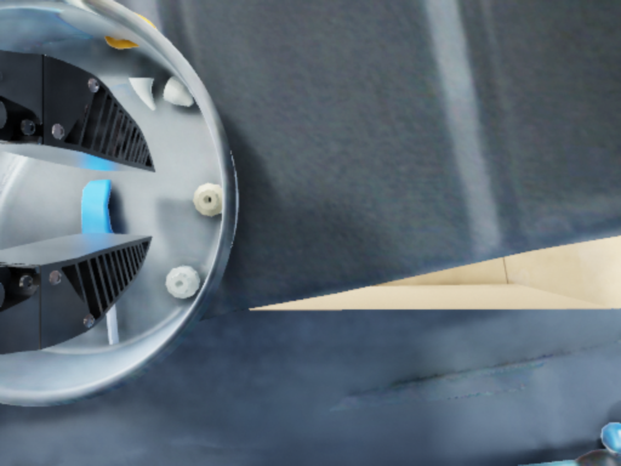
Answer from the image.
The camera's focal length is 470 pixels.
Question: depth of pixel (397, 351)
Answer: The camera is 31.3 cm from pixel (397, 351).

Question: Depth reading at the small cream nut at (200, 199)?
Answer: That's 20.3 cm.

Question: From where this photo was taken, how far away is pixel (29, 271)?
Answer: The camera is 11.7 cm from pixel (29, 271).

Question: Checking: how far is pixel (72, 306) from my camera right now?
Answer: 13.2 cm.

